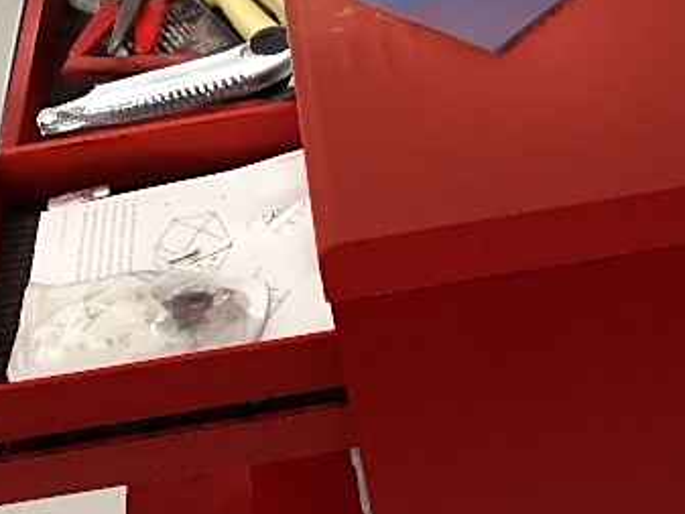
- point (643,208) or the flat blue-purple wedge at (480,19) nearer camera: Point (643,208).
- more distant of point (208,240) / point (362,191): Point (208,240).
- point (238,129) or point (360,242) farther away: Point (238,129).
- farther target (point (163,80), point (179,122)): Point (163,80).
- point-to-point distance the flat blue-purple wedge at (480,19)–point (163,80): 271 mm.
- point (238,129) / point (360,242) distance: 209 mm.
